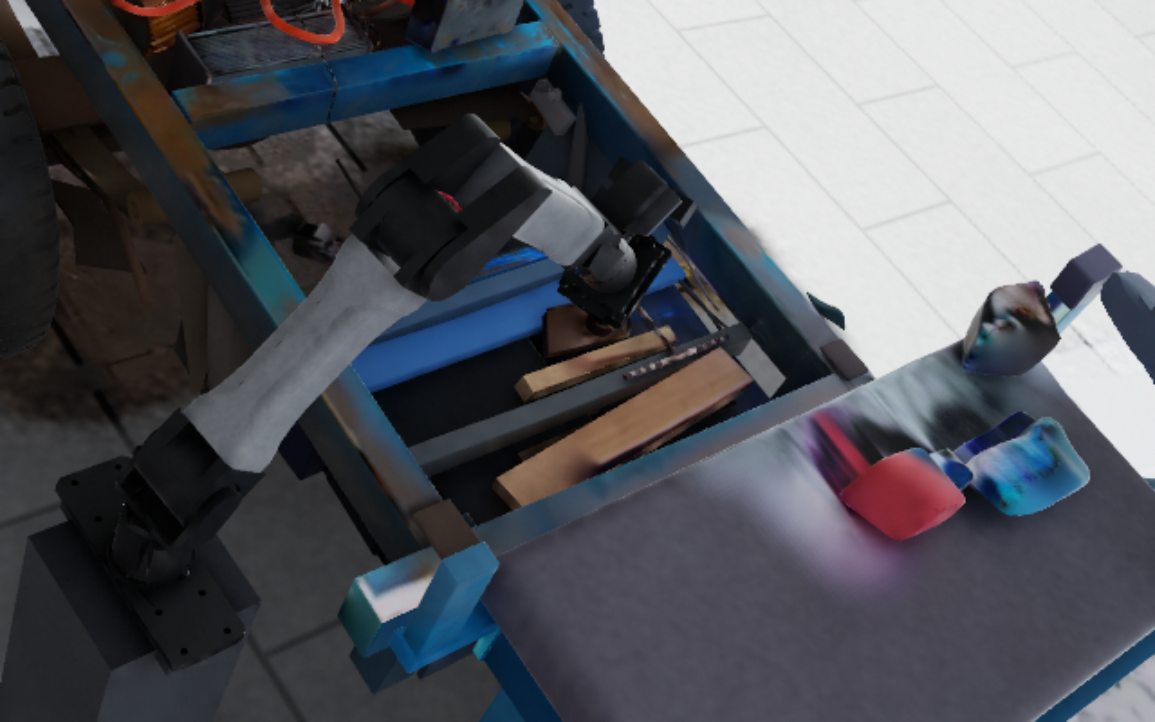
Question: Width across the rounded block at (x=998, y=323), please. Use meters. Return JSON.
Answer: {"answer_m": 0.10}

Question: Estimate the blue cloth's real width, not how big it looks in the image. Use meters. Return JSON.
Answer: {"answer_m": 0.07}

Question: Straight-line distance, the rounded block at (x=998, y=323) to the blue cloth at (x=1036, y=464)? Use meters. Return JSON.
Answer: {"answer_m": 0.16}

